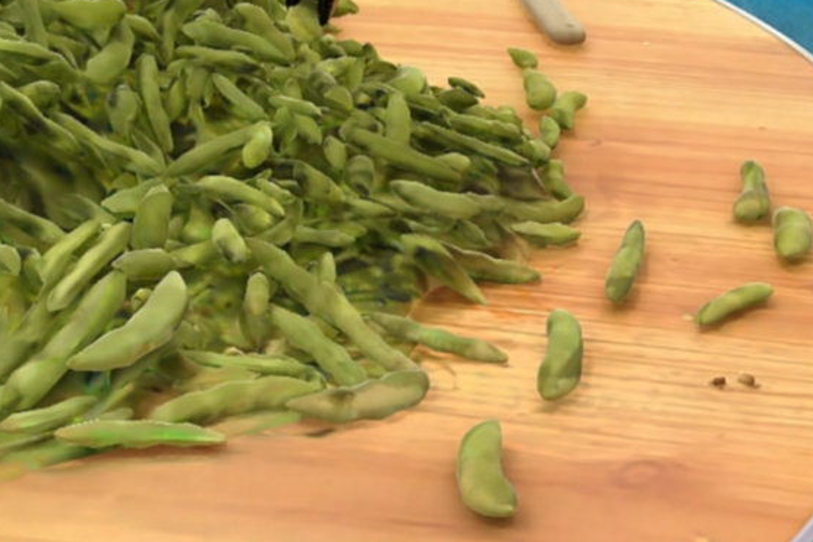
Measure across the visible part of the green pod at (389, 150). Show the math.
Actual span ≈ 4.6 cm
Edge pixels: (351, 133), (459, 182)
Apparent span = √((459 - 351)² + (182 - 133)²) = 119 px
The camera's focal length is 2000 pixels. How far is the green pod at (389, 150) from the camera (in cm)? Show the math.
Distance from the camera = focal length · actual span / apparent span = 2000 · 4.6 / 119 = 77.3 cm
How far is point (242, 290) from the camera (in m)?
0.735
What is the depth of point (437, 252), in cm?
74.9
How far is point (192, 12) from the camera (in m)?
0.858
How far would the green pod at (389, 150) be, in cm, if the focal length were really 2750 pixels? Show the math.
Distance from the camera = focal length · actual span / apparent span = 2750 · 4.6 / 119 = 106.3 cm
